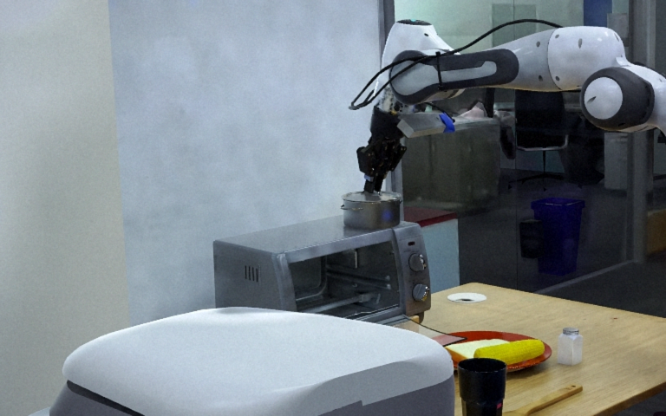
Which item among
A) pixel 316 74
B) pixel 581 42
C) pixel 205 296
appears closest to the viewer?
pixel 581 42

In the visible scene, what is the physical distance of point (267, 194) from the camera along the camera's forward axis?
8.222 feet

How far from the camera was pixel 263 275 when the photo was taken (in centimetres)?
217.7

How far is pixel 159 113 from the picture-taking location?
228.3cm

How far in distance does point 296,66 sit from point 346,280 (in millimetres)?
481

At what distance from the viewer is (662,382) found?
2.136 m

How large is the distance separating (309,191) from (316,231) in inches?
11.17

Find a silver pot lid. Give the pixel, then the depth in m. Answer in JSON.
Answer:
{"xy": [362, 196], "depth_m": 2.362}

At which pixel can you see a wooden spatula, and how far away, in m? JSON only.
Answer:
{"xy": [550, 399], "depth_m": 2.024}

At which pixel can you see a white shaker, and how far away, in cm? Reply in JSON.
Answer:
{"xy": [569, 348], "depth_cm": 223.8}

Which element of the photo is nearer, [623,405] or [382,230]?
[623,405]

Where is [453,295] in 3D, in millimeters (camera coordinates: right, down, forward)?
(289, 208, 2799)

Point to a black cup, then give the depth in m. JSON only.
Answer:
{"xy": [477, 390], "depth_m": 1.798}

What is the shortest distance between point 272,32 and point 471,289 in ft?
2.701

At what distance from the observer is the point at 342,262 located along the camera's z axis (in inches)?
96.82

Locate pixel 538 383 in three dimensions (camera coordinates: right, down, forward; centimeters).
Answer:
(37.5, 32.1, 214.1)

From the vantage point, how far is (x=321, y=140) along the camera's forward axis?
103.03 inches

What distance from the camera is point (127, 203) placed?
2.240 meters

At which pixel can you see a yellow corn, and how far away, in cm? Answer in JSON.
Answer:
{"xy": [536, 347], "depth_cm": 223.2}

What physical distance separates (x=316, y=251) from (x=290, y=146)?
405mm

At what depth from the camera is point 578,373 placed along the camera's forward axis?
7.207 feet

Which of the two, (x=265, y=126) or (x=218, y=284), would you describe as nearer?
(x=218, y=284)
